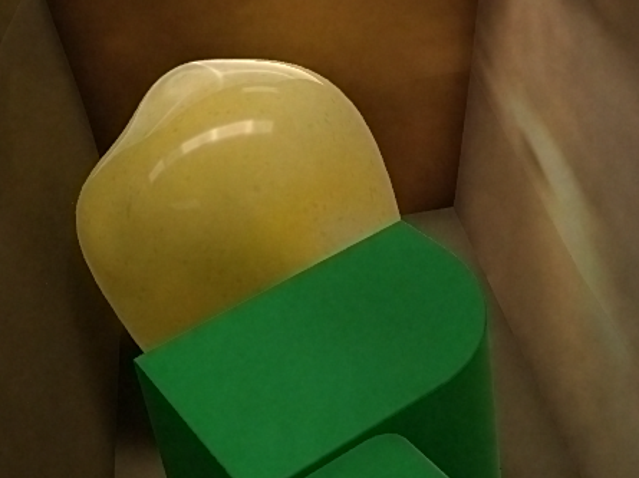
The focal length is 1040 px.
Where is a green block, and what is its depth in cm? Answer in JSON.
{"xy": [319, 422], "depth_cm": 15.7}
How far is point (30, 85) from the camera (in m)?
0.253
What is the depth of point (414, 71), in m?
0.289
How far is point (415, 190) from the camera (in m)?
0.307
